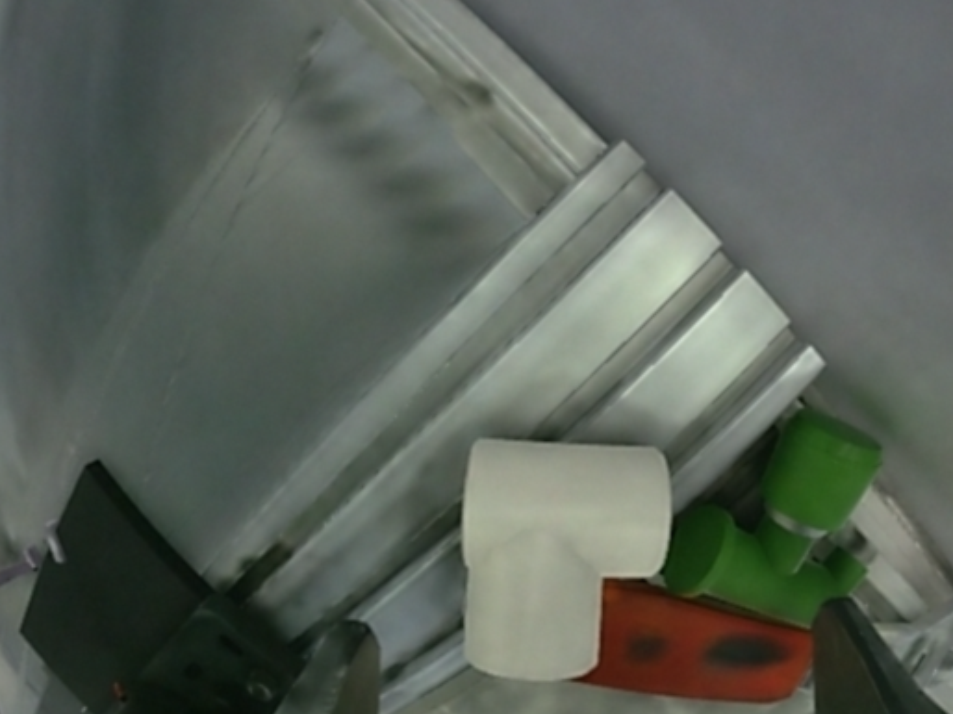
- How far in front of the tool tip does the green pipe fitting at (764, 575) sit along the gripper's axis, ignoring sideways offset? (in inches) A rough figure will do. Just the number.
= 2
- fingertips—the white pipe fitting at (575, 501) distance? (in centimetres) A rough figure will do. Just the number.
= 4
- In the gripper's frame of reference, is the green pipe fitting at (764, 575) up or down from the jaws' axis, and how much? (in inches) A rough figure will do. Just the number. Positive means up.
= -1
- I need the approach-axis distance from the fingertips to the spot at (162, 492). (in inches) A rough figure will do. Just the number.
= 2
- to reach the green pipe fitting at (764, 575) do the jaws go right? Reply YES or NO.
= YES
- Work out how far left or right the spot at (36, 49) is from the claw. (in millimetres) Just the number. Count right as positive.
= -229
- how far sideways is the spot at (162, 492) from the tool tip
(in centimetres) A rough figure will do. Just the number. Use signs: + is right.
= -15
